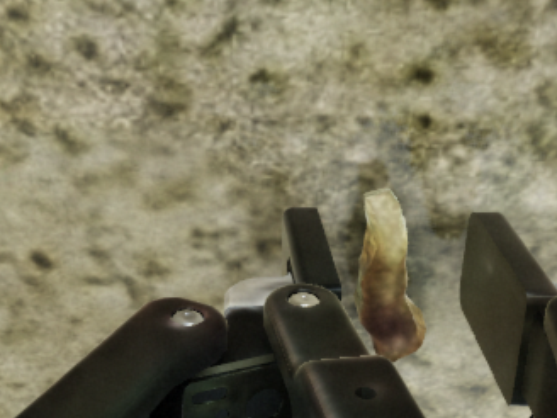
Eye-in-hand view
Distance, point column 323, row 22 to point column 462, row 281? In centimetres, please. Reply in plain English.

~6.3 centimetres

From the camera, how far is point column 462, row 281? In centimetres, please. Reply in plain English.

Roughly 17.7 centimetres from the viewpoint.

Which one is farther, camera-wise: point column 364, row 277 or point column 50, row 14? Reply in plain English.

Looks like point column 364, row 277.

